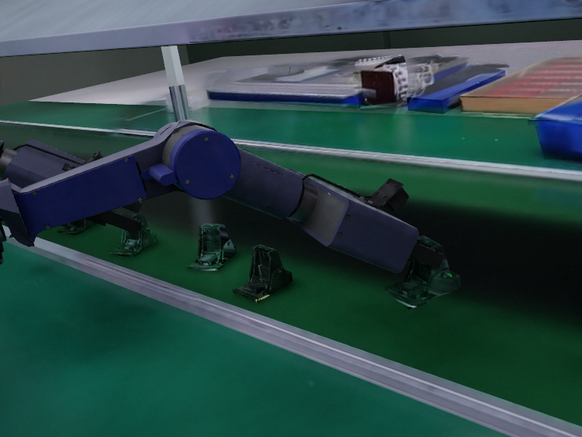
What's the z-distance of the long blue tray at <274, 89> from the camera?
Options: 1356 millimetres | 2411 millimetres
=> 2411 millimetres
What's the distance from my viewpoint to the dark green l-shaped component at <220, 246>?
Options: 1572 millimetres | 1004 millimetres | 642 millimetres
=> 1004 millimetres
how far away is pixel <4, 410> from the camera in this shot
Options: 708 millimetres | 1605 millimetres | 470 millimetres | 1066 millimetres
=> 708 millimetres
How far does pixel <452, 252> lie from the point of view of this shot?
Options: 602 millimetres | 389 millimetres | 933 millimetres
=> 933 millimetres
